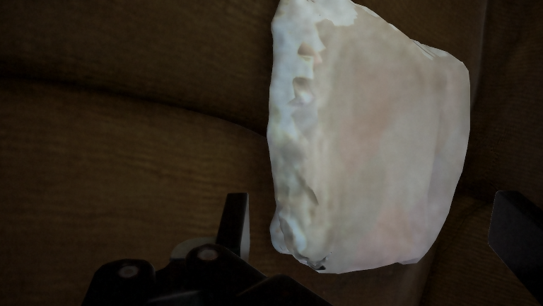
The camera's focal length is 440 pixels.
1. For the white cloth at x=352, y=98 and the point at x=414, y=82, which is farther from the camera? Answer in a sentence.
Seen from the camera, of the white cloth at x=352, y=98 and the point at x=414, y=82 the further one is the point at x=414, y=82.
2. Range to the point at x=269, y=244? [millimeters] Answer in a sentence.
The estimated depth of the point at x=269, y=244 from the camera is 228mm.
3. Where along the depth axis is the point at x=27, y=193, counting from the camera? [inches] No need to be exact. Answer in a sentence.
In camera coordinates, the point at x=27, y=193 has a depth of 6in.
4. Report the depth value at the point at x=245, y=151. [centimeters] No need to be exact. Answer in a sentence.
Seen from the camera, the point at x=245, y=151 lies at a depth of 22cm.
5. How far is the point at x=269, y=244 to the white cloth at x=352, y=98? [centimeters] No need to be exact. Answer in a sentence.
The distance from the point at x=269, y=244 to the white cloth at x=352, y=98 is 9cm.
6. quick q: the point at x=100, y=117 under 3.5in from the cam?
No
